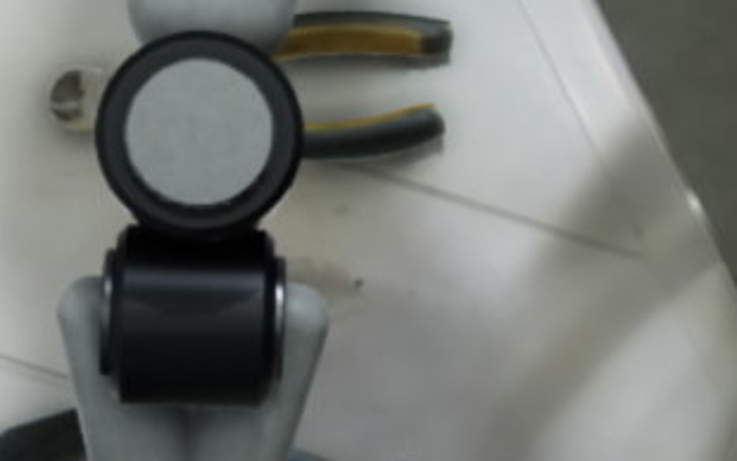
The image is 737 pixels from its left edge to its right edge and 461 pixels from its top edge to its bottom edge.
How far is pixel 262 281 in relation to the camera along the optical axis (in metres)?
1.022

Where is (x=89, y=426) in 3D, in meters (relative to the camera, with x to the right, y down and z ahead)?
(-0.090, 0.063, 1.051)

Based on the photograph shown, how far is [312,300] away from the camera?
3.416 feet

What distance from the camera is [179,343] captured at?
1.019 meters

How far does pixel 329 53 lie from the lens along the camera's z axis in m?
1.309

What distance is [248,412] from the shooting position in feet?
3.428

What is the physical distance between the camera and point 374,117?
129.3 cm

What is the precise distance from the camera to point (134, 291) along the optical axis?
1.019m

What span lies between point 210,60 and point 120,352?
0.098m

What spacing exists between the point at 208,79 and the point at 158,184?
0.116 ft

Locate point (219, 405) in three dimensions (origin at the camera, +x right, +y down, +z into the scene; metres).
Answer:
(-0.047, 0.056, 1.039)

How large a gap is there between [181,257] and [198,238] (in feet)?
0.079

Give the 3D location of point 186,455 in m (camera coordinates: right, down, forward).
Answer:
(-0.059, 0.073, 1.054)

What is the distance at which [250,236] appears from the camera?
1.037m

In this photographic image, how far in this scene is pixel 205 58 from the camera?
3.265 ft
